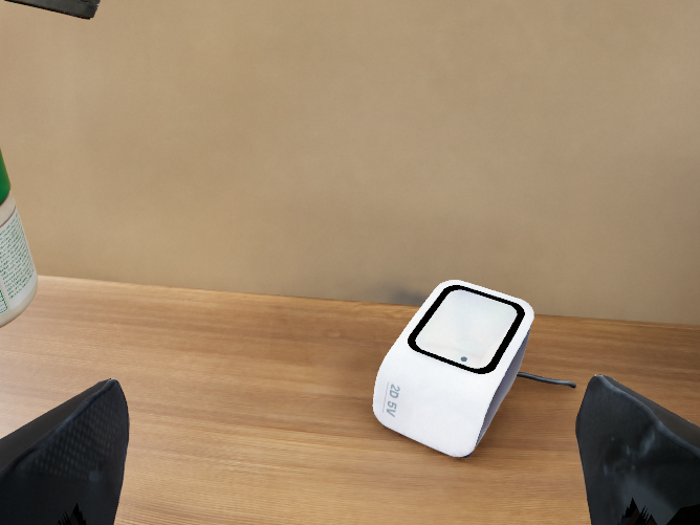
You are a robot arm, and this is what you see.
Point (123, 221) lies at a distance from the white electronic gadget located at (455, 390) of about 0.428 m.
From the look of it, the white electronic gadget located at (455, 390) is 0.376 m from the camera.
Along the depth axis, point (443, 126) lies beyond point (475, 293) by 0.090 m.
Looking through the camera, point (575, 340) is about 0.559 m away.
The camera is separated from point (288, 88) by 0.530 m.
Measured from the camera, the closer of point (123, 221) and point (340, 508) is point (340, 508).
